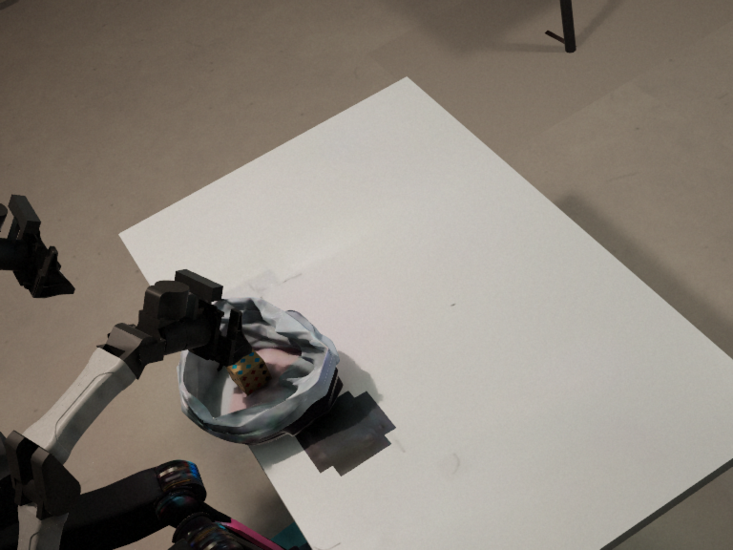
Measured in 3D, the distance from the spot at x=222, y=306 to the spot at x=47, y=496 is 1.7ft.
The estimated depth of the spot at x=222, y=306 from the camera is 6.6ft.
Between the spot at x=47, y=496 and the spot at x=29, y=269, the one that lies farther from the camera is the spot at x=29, y=269.
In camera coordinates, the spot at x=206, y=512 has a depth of 7.2ft.
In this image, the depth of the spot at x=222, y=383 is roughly 6.7ft.
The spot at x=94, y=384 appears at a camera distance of 5.5ft.
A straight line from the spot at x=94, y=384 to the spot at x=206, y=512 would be 2.0ft long.
